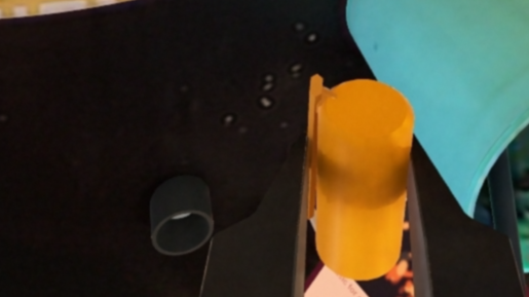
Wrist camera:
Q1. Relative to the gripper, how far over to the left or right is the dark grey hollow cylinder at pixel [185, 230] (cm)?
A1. left 6.7

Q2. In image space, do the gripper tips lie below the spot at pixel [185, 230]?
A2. no

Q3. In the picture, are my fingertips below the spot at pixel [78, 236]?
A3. no

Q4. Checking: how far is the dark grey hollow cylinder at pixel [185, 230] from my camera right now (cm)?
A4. 29.5

